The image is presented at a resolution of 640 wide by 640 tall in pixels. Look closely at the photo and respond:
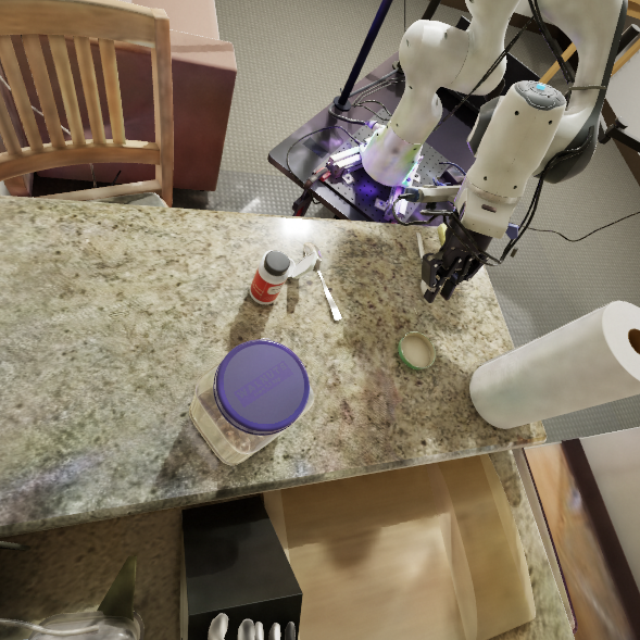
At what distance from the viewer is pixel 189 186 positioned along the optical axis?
5.970ft

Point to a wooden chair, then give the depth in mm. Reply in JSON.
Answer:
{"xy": [26, 8], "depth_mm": 758}

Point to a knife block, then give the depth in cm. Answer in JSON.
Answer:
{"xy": [239, 563], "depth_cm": 52.1}

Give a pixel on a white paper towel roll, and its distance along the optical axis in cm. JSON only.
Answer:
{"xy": [530, 381], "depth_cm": 67.5}

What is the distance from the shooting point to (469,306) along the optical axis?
0.900 meters

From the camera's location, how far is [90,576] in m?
0.576

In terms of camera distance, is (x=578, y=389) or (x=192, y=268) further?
(x=192, y=268)

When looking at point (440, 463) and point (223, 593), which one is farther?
point (440, 463)

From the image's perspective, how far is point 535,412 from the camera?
700mm

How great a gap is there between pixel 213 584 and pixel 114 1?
1.028 metres

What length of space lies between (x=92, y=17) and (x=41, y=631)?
1.018 m

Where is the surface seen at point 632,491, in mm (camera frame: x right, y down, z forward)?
(1332, 732, 1785)

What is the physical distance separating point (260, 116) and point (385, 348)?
1.998 m

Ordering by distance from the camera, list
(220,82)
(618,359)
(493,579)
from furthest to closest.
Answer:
(220,82) → (493,579) → (618,359)

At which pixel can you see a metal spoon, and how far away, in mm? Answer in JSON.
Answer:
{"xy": [331, 303], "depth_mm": 775}

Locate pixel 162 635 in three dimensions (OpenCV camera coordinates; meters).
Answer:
(-0.224, 0.448, 0.576)

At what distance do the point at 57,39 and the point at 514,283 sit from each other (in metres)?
2.355

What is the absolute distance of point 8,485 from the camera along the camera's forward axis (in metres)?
0.503

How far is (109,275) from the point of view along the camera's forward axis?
2.161ft

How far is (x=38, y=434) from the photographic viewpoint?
21.10 inches

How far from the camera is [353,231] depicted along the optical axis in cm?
87.7
